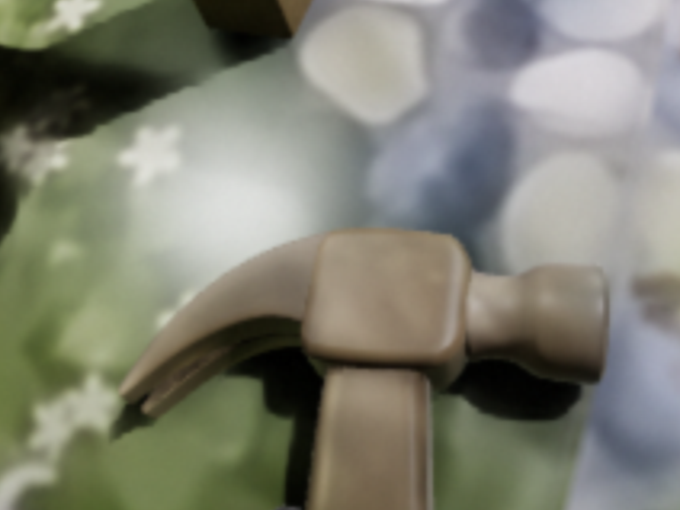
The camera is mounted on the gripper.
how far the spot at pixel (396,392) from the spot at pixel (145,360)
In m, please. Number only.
0.063
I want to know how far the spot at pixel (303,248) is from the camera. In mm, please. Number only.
194
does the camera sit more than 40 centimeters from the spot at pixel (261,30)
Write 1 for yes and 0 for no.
0
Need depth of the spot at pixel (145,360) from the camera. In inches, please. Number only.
7.6
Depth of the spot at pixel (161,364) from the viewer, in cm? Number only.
19.2
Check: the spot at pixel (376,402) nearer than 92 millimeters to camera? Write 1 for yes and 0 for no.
0
